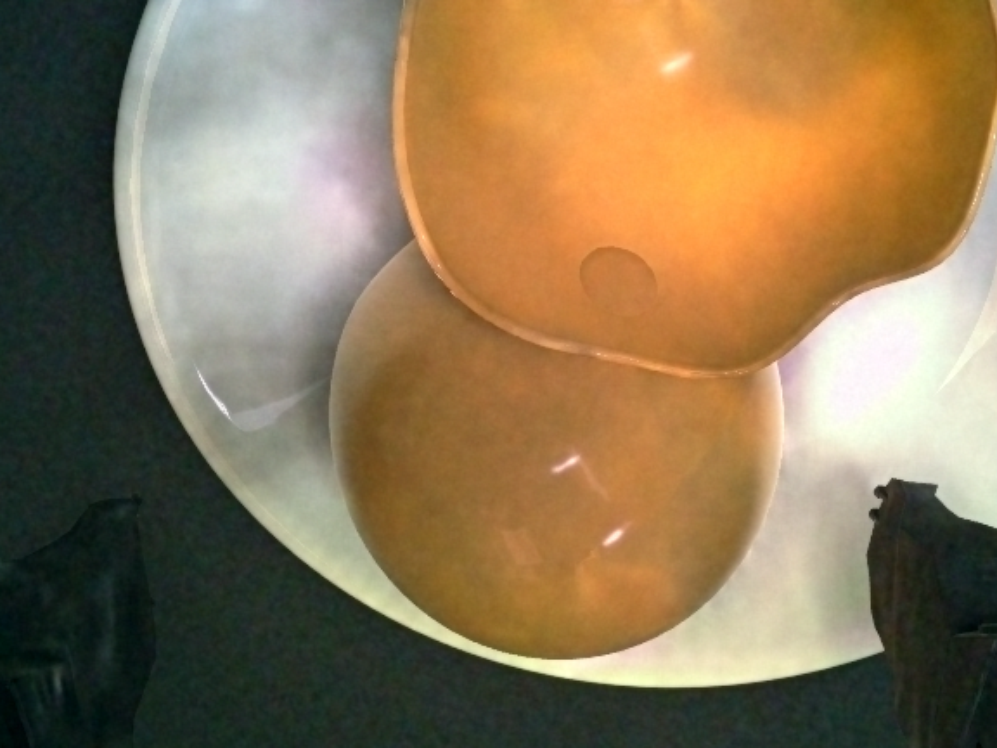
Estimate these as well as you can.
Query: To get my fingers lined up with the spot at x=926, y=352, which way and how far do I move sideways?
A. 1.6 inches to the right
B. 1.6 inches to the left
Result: A.
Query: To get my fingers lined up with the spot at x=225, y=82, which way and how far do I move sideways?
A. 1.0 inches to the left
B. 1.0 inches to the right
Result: A.
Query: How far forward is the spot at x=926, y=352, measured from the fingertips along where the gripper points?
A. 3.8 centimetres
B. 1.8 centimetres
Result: B.
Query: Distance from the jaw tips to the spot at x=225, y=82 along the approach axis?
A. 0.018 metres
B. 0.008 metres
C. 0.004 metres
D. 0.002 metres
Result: A.
